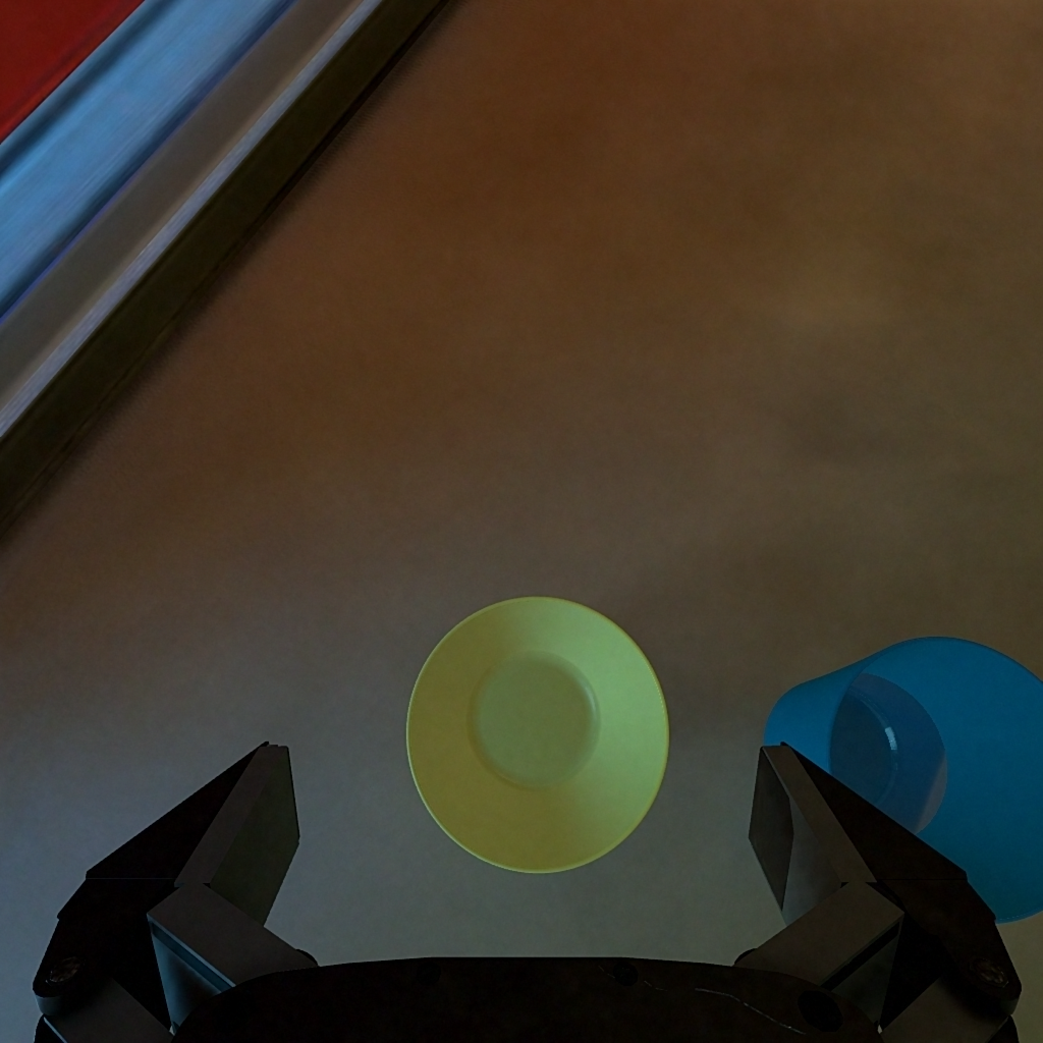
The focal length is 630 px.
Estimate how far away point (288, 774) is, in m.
0.140
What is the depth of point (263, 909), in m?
0.127
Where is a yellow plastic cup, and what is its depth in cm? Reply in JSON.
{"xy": [505, 709], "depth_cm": 26.9}
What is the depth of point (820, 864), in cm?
11.2
